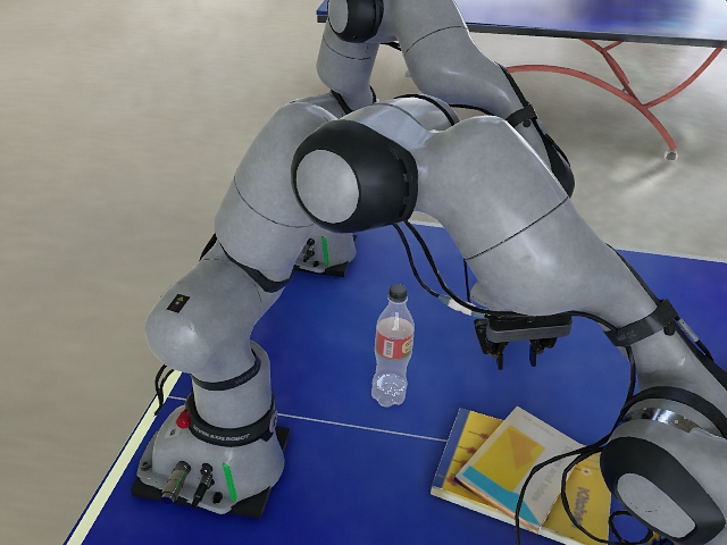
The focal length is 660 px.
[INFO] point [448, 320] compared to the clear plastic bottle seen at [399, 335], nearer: the clear plastic bottle seen at [399, 335]
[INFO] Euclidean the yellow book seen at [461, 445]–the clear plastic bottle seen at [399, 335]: 210 millimetres
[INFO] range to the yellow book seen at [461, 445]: 1101 millimetres
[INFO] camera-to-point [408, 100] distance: 664 millimetres
